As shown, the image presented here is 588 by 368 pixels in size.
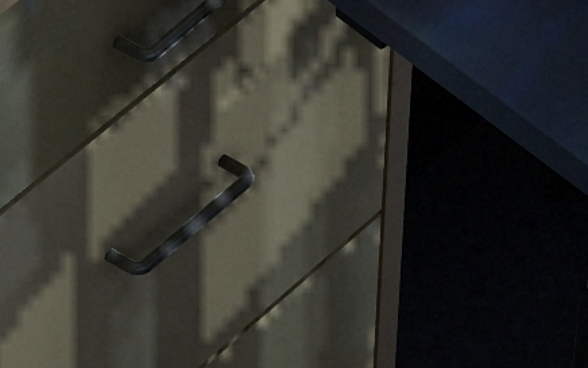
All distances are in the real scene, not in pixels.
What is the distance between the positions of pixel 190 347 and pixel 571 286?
59.8cm

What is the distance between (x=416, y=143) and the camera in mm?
3684

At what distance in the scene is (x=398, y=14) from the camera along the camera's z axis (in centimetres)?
278.5

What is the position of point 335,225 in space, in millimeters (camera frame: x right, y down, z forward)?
(24, 25, 3265)

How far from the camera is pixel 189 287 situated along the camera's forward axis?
314.8 cm

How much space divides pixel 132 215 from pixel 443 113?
0.68 meters

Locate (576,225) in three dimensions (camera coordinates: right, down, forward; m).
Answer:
(0.192, 0.028, 3.772)

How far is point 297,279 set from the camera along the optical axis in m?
3.26

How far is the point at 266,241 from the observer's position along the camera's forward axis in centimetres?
320.1

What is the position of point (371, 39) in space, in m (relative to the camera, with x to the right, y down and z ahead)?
(0.040, -0.074, 2.845)

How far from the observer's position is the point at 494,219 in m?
3.77

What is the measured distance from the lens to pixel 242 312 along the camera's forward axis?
10.551 feet

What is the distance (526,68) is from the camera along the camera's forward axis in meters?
2.76

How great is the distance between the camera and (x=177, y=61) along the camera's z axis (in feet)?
9.90

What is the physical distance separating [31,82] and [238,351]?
0.38 metres
